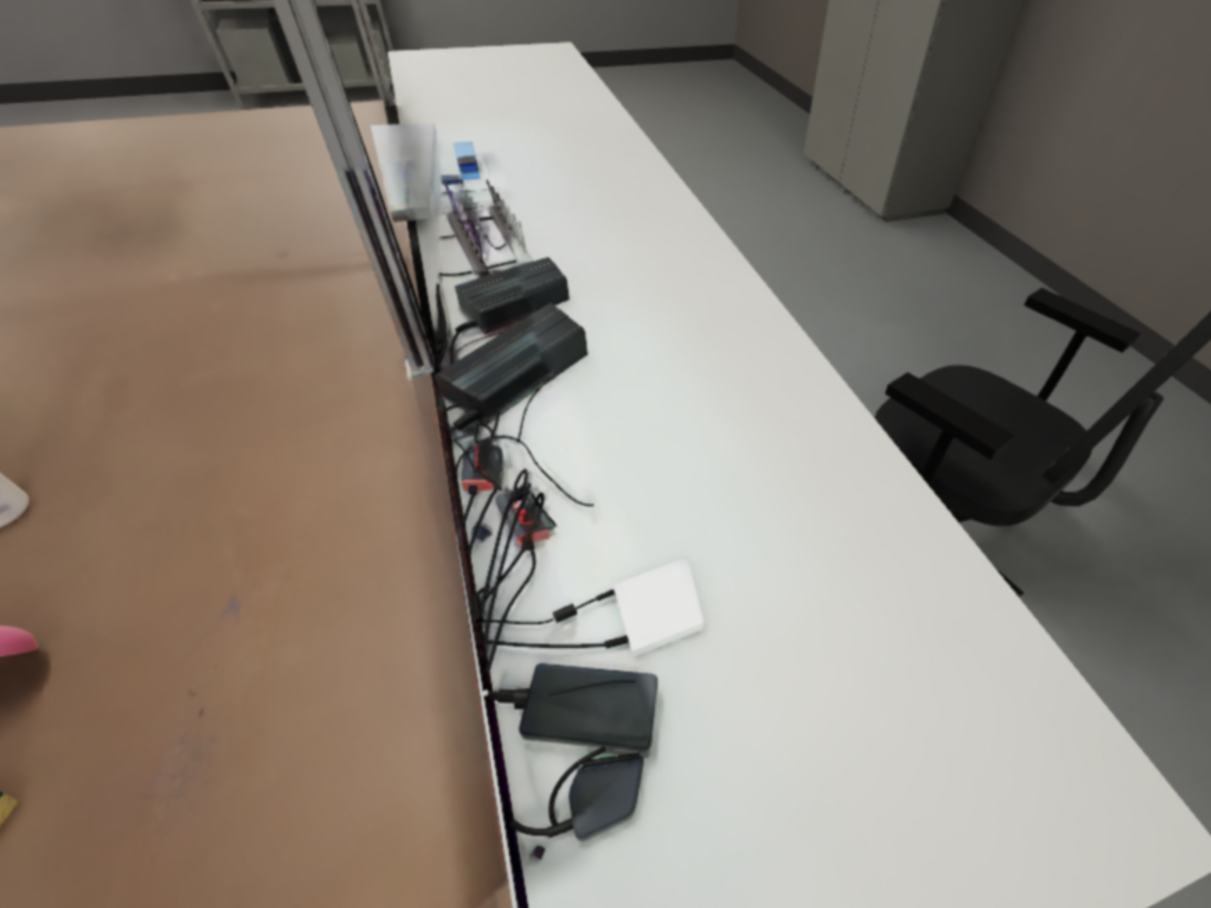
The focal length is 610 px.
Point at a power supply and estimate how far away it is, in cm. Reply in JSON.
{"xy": [490, 302], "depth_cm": 126.6}
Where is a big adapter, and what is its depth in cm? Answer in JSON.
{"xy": [620, 707], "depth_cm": 74.3}
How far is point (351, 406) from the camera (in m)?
1.103
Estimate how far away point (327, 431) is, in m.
1.060
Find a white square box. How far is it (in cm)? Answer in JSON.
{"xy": [672, 605], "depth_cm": 85.9}
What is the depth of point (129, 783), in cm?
68.9
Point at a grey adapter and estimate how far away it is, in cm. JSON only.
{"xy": [608, 787], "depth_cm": 69.7}
